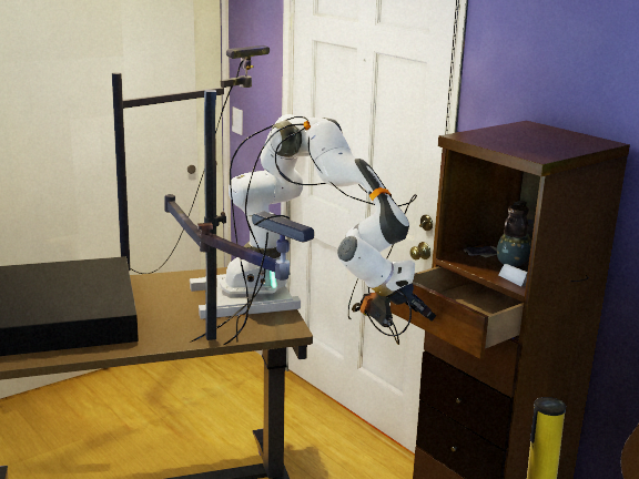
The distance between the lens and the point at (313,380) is 12.7ft.
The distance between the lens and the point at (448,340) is 7.4ft.
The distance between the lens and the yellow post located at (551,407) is 6.1ft.
